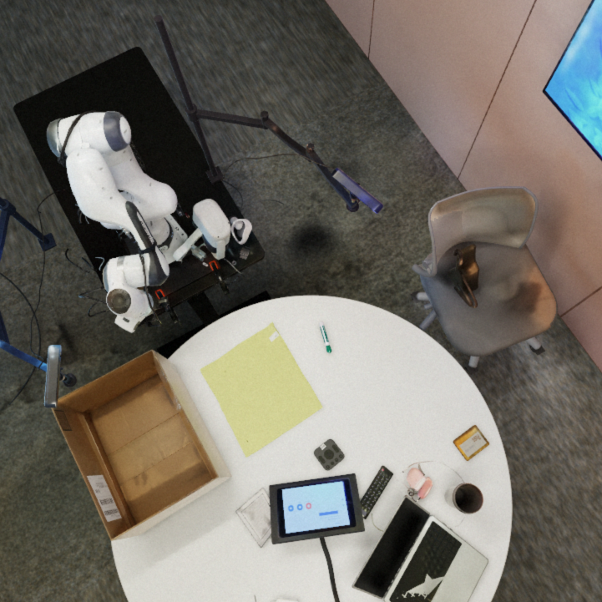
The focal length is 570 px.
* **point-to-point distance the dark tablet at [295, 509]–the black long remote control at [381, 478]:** 1 foot.
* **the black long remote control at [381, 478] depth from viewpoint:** 6 feet.
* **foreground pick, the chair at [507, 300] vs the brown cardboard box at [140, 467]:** The brown cardboard box.
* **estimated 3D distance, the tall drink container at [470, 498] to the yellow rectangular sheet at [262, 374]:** 3 feet.
